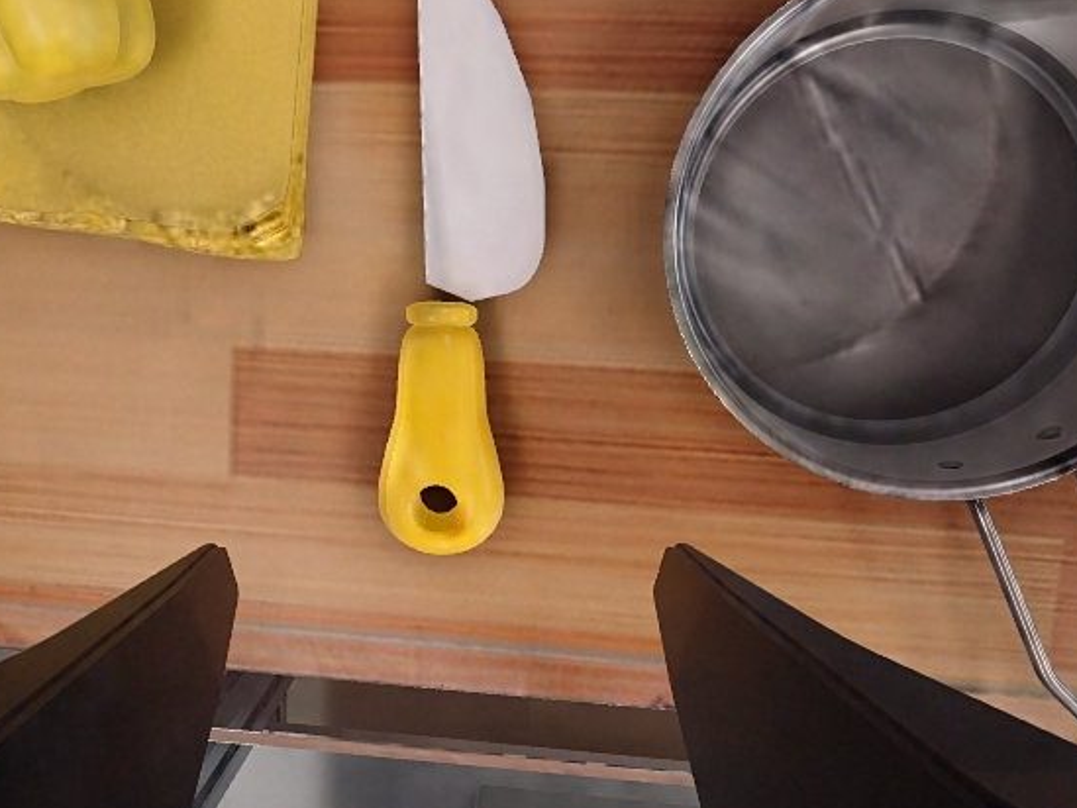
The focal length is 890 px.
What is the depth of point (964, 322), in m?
0.188
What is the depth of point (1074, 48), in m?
0.170
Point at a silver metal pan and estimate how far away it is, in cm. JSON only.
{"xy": [960, 246], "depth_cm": 18.6}
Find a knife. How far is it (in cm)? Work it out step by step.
Location: (491, 214)
Endpoints: (421, 122), (533, 119)
Apparent span = sqrt((533 - 421)**2 + (122 - 119)**2) = 112 px
Physical span ~ 2.4 cm
Distance from the camera = focal length * physical span / apparent span = 890 * 2.4 / 112 = 19.1 cm
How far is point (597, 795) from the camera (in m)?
0.558
